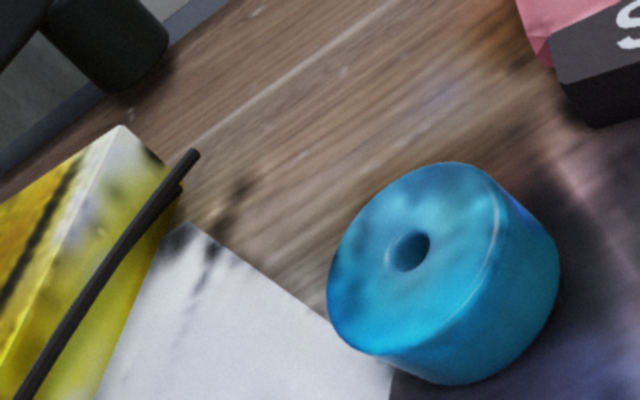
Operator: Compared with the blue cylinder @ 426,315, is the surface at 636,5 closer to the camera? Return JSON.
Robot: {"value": false}
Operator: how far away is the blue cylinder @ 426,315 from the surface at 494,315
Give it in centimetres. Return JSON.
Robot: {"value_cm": 1.7}
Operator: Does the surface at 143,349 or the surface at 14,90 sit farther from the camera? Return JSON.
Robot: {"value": "surface at 14,90"}
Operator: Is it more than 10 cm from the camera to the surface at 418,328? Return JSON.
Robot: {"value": true}
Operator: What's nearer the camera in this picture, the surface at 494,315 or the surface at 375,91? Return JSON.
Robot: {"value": "surface at 494,315"}
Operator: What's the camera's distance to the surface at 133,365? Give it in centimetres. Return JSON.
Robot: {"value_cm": 35.0}
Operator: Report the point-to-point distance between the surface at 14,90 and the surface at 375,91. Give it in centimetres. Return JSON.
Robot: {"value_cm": 134.3}
